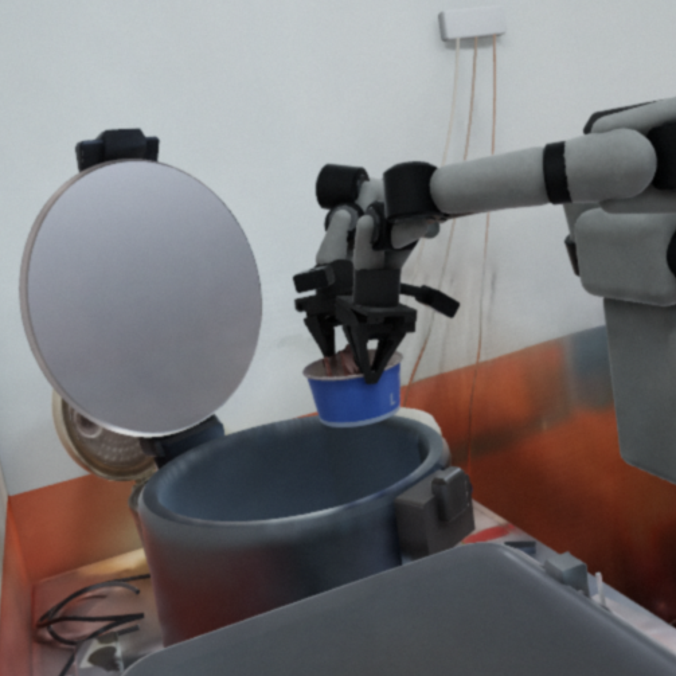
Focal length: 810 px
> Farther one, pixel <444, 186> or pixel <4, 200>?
Pixel <4, 200>.
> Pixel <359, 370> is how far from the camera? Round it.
1.0 m.
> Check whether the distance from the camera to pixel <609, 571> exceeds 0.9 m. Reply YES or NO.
YES.
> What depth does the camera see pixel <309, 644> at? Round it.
0.5 m.
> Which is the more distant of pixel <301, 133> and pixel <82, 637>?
Pixel <301, 133>.
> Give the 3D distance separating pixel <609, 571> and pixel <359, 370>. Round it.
1.3 m.
